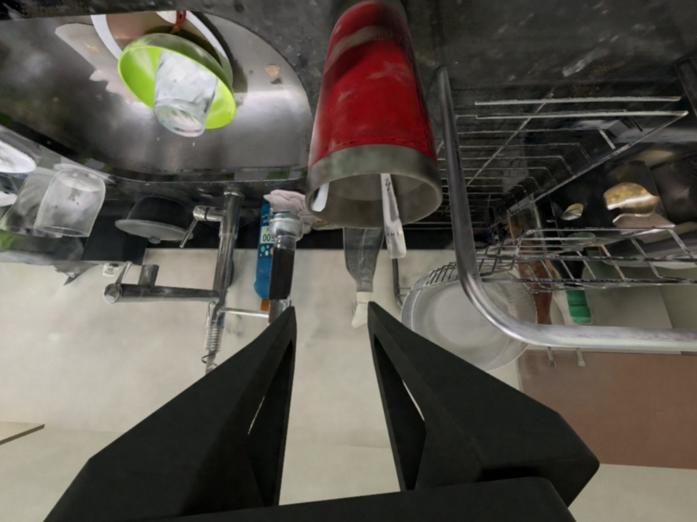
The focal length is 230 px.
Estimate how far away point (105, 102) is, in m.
0.468
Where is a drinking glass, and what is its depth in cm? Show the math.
Location: (74, 194)
Endpoints: (61, 234), (82, 170)
Span in the image = √((82 − 61)² + (234 − 170)²) = 67 px
Real span ≈ 13.2 cm
Depth = focal length × real span ÷ span in the image = 230 × 13.2 ÷ 67 = 45.3 cm
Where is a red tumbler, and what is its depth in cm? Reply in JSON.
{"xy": [350, 141], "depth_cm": 13.1}
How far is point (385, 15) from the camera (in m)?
0.168
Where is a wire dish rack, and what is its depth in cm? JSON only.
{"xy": [600, 338], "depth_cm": 16.7}
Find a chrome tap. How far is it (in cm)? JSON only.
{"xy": [281, 227], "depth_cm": 32.4}
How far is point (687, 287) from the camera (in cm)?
54.0
